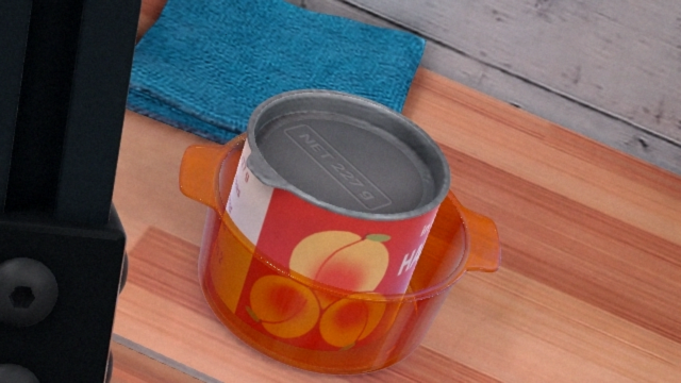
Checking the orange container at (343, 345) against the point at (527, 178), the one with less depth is the orange container at (343, 345).
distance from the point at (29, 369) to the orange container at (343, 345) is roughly 27.5 centimetres
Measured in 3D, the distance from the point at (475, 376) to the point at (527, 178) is 12.6 centimetres.
